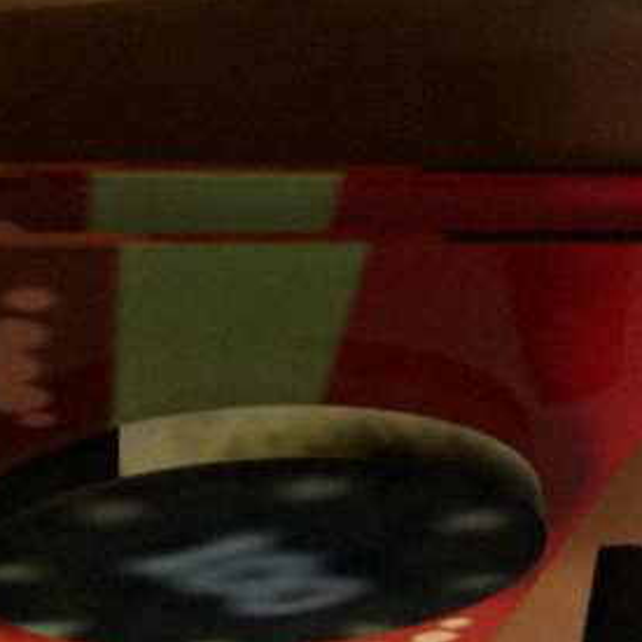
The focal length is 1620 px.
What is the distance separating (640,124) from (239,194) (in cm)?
2.0

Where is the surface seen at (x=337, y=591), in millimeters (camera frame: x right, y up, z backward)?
(1, -19, -116)

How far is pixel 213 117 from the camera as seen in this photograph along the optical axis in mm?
79

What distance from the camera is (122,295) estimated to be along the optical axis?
83 mm

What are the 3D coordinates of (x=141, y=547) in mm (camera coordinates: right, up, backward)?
(-11, -14, -105)

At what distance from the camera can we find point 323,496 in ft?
0.32

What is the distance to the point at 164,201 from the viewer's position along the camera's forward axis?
8.0 cm

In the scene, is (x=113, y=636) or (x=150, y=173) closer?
(x=150, y=173)

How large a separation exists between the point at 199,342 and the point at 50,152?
0.01 meters

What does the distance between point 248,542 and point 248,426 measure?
1.4 cm

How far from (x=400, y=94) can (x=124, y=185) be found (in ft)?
0.05

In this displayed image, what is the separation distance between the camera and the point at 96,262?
7.9 cm

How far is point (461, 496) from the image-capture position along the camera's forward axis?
3.97 inches

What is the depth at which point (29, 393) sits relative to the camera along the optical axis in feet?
0.30

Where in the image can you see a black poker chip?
[218,568]

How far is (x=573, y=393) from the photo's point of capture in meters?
0.10

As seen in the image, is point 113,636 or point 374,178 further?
point 113,636
